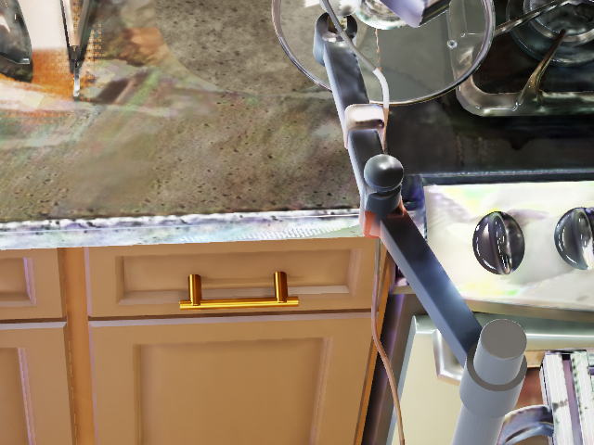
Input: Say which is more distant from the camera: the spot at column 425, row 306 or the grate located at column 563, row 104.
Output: The grate located at column 563, row 104 is the farther one.
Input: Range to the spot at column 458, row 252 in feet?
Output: That's 6.7 ft.
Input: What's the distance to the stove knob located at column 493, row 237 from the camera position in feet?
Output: The camera is 6.6 ft from the stove knob located at column 493, row 237.
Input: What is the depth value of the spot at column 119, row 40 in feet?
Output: I'd estimate 6.9 ft.
